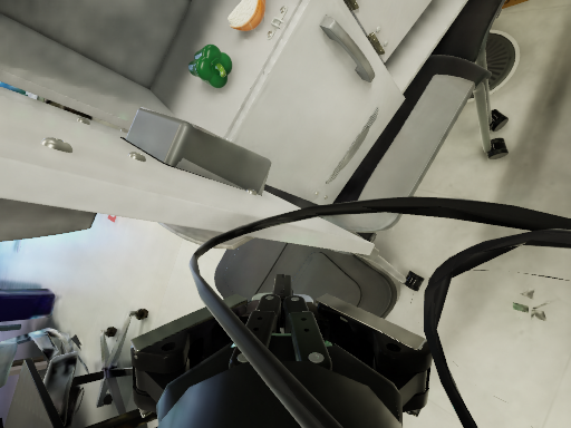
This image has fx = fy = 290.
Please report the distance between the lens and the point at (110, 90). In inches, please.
It's roughly 14 in from the lens.
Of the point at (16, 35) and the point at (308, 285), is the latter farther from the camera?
yep
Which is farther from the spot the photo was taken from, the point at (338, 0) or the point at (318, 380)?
Looks like the point at (338, 0).
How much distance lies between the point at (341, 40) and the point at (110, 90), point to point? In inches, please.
Close to 12 in.
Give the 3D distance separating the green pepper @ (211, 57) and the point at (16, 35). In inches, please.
Approximately 9 in.
